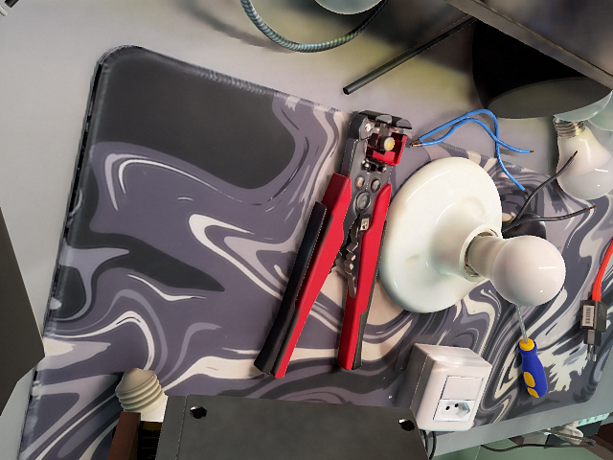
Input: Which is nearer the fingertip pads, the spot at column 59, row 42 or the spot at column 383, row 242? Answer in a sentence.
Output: The spot at column 59, row 42 is nearest.
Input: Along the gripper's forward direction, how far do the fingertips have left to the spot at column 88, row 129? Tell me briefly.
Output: Looks like 23.7 cm.
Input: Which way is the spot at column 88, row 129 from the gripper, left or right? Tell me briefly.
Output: left
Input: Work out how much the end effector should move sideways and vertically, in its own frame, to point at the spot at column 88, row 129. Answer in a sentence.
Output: To line the gripper up with the spot at column 88, row 129 in its own frame, it should move 13.0 cm left and 5.9 cm down.
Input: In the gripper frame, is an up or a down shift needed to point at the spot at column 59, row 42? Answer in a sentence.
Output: In the tool frame, the vertical direction toward the spot at column 59, row 42 is down.
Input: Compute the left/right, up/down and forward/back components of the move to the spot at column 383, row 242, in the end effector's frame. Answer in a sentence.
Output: Move the gripper 4.4 cm right, 18.8 cm down and 35.8 cm forward.
